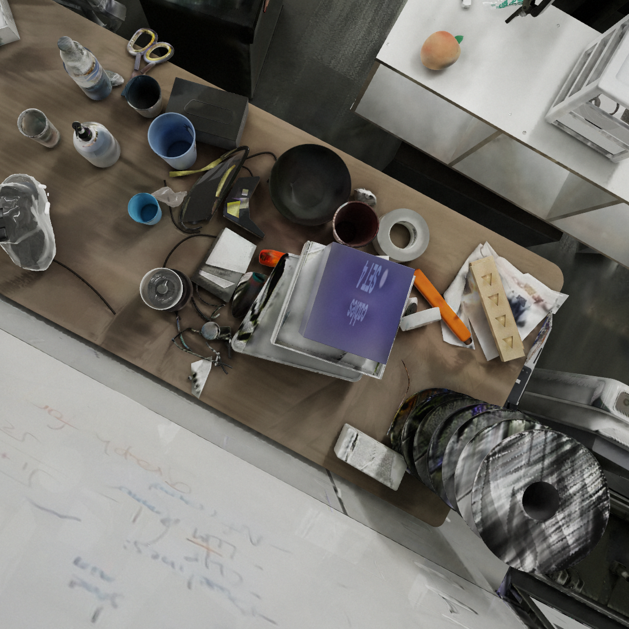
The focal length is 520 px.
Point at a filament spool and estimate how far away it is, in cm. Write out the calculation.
Position in the image: (567, 489)
Opposite edges: (484, 542), (582, 444)
Size in the image = √((582 - 484)² + (542 - 444)²) = 139 px
Actual size ≈ 19.8 cm
Distance = focal length · actual size / size in the image = 520 · 19.8 / 139 = 74.1 cm
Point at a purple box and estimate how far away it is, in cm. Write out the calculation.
Position in the image: (368, 293)
Opposite edges: (341, 350), (371, 254)
Size in the image = √((371 - 341)² + (350 - 254)²) = 101 px
Actual size ≈ 17.3 cm
Distance = focal length · actual size / size in the image = 520 · 17.3 / 101 = 89.1 cm
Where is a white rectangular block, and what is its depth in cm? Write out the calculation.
Position in the image: (355, 448)
Opposite edges: (338, 438), (403, 475)
Size in the image = √((403 - 338)² + (475 - 438)²) = 75 px
Actual size ≈ 15.1 cm
Distance = focal length · actual size / size in the image = 520 · 15.1 / 75 = 104.7 cm
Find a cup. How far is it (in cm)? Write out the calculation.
Position in the image: (38, 125)
Opposite edges: (18, 116), (61, 137)
Size in the image = √((61 - 18)² + (137 - 116)²) = 48 px
Actual size ≈ 10.2 cm
Distance = focal length · actual size / size in the image = 520 · 10.2 / 48 = 110.5 cm
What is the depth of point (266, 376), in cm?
114.2
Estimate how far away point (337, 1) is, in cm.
198.3
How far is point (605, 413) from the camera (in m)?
1.480
